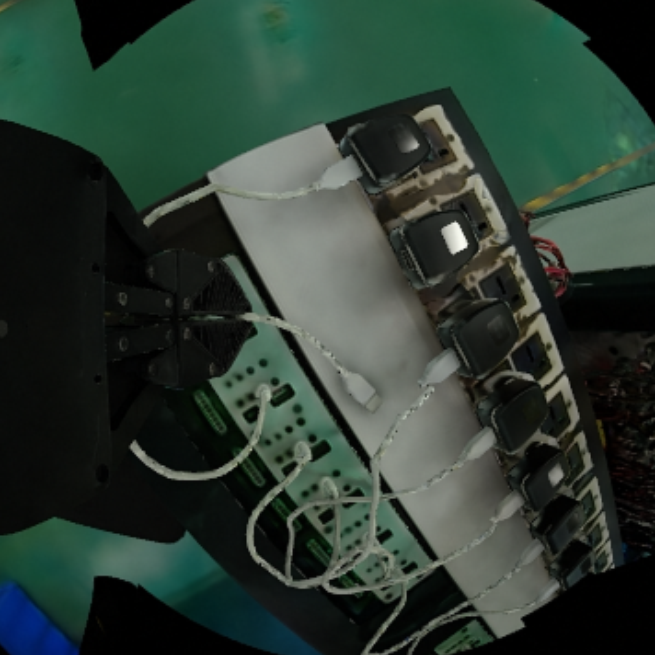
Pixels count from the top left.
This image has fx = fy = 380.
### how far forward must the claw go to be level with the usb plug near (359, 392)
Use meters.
Roughly 0.071 m ahead of the tips.

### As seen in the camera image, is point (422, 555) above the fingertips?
No.

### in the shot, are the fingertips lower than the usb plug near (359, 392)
No.

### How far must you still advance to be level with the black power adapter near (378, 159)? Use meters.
About 0.029 m.

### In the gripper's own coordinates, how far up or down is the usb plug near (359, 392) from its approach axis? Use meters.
0.054 m down.

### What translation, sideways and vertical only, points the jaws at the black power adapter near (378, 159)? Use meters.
Shift it 0.076 m to the right and 0.094 m up.

